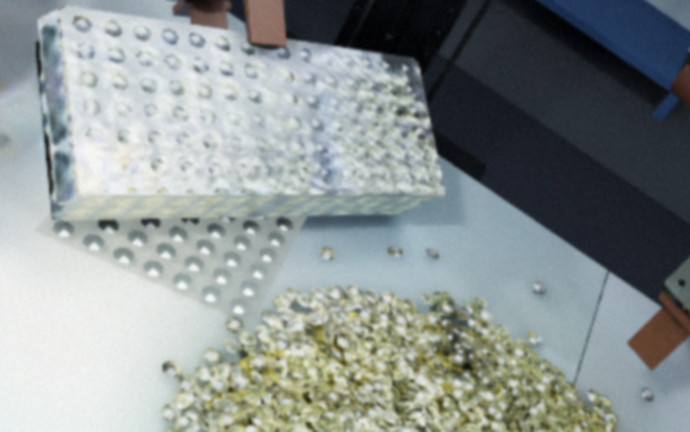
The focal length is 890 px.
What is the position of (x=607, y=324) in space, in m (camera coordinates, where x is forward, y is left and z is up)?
(0.772, -0.233, -0.096)

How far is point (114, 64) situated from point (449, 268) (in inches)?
12.23

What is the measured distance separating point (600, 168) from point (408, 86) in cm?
188.3

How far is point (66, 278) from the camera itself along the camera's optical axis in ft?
1.918

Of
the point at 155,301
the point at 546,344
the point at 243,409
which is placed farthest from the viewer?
the point at 546,344

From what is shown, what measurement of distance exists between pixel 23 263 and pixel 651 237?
6.663 feet

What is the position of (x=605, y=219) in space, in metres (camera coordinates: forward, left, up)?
(2.300, -0.690, -0.008)

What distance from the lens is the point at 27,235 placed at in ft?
1.954

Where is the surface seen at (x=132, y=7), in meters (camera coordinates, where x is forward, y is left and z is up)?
(0.804, 0.181, 0.181)

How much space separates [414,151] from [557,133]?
6.231ft

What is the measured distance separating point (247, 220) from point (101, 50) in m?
0.162

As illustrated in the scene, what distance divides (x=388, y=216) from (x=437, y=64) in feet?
5.878

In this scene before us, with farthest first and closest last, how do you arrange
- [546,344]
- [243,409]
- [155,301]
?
[546,344] > [155,301] > [243,409]

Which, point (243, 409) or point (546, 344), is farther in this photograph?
point (546, 344)

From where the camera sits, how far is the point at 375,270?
2.300ft

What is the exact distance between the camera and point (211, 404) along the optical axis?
1.839 ft

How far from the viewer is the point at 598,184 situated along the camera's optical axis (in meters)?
2.404

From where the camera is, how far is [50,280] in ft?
1.900

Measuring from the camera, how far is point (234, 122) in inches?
24.11

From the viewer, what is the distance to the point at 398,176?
0.674m

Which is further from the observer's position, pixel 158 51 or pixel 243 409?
pixel 158 51

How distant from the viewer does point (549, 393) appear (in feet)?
2.192
